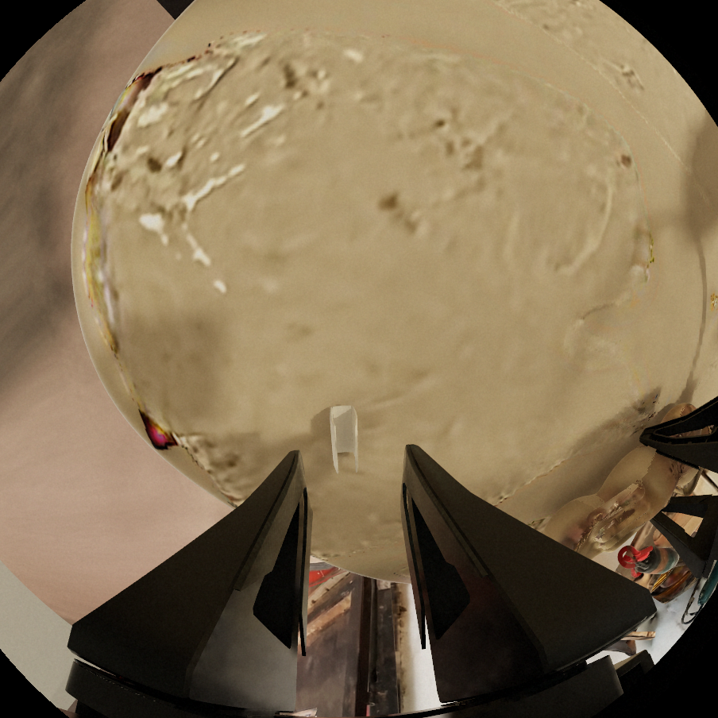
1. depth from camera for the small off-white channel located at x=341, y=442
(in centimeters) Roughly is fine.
Looks like 13 cm.
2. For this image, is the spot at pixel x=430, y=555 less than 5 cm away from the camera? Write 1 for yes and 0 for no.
0
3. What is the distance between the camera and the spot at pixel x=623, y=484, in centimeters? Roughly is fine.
13 cm.
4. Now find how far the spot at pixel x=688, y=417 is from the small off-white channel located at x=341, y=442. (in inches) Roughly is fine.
My estimate is 9 in.
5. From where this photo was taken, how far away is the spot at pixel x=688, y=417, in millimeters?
About 122 mm from the camera.
